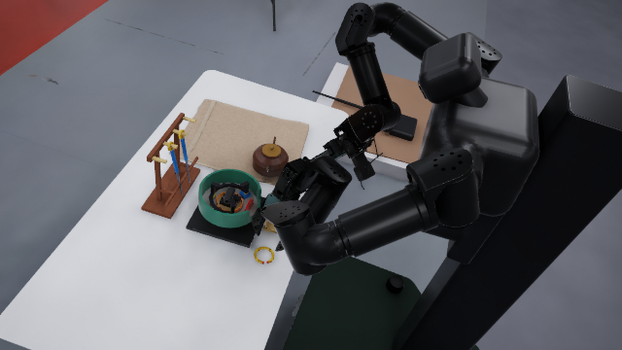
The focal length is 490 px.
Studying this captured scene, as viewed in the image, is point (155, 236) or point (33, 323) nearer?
point (33, 323)

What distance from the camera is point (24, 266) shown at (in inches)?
81.33

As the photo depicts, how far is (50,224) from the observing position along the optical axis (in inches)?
87.85

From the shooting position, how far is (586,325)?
2332 millimetres

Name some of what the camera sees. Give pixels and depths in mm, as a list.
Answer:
- trivet (215,187): 1382 mm
- kettle (269,158): 1527 mm
- peg stand (167,197): 1428 mm

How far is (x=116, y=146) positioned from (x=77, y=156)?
0.199m

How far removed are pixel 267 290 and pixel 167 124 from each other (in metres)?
0.714

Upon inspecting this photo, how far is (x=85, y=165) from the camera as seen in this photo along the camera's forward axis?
98.65 inches

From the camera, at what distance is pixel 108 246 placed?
50.99 inches

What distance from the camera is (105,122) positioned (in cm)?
274.7

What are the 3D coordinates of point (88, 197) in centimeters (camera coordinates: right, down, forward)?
(-108.4, 11.2, 237.0)

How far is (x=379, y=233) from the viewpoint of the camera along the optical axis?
872mm

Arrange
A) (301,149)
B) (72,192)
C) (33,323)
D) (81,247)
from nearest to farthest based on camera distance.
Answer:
(33,323), (81,247), (301,149), (72,192)

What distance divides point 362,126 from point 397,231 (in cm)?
46.6

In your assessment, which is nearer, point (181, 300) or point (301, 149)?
point (181, 300)

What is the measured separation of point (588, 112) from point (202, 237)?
98.9cm

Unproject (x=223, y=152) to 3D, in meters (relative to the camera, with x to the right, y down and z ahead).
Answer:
(-0.291, -0.075, 1.604)

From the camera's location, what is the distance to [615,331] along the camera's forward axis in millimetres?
2337
